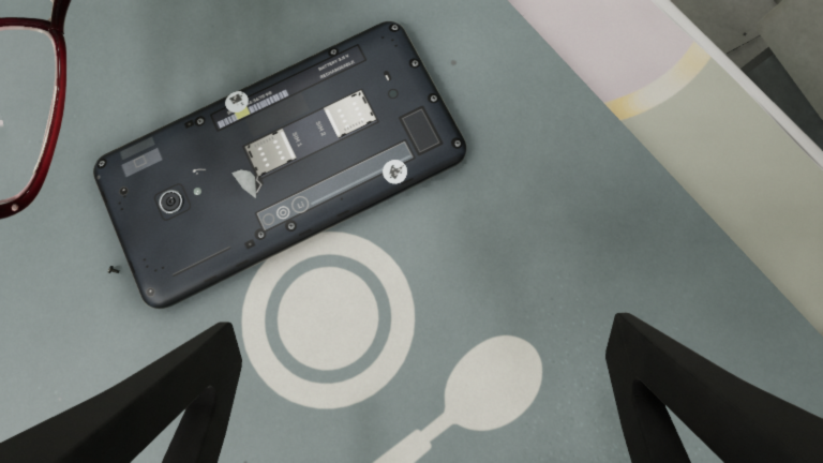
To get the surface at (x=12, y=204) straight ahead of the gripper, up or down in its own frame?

It's up.

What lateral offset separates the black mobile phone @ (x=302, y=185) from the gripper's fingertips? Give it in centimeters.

Roughly 5.1 cm left.

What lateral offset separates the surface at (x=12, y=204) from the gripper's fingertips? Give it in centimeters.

Roughly 12.0 cm left.

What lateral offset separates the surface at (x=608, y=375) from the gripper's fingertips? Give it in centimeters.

Roughly 7.7 cm right.

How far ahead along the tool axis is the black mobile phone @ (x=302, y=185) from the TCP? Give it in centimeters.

Around 9.9 cm forward.

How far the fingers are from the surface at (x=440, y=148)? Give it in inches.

Distance is 4.3 in.

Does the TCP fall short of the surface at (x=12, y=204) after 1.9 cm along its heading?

yes

